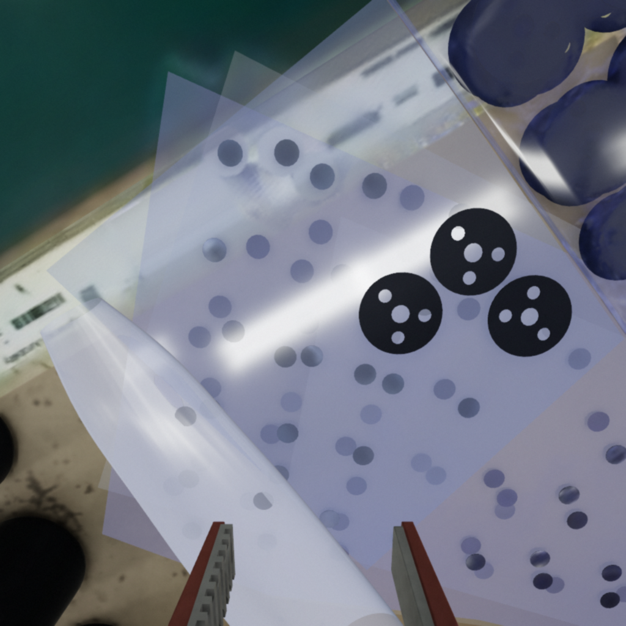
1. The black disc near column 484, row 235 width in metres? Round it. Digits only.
0.05
